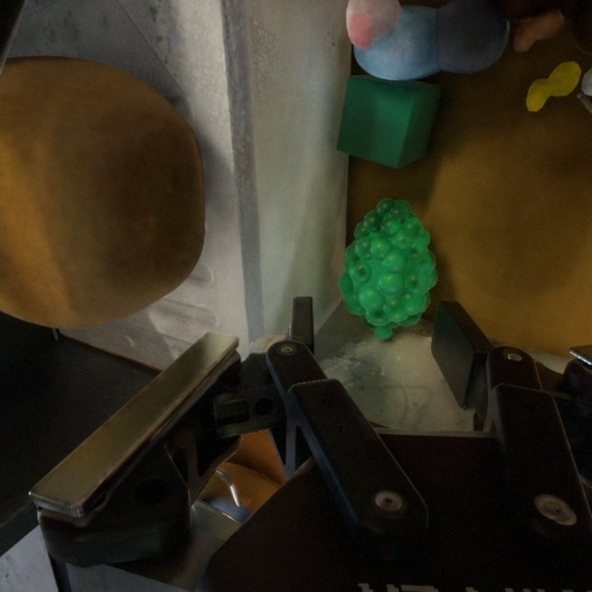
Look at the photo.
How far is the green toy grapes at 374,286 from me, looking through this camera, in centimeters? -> Estimated at 19.8 cm.
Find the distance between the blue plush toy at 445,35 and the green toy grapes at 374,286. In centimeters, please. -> I get 9.6 cm.
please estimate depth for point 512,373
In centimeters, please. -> Depth: 11.5 cm.
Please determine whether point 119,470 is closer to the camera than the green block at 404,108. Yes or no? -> Yes
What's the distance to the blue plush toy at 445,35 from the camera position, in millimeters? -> It's 145 mm away.
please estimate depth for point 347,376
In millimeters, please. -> Roughly 198 mm from the viewpoint.
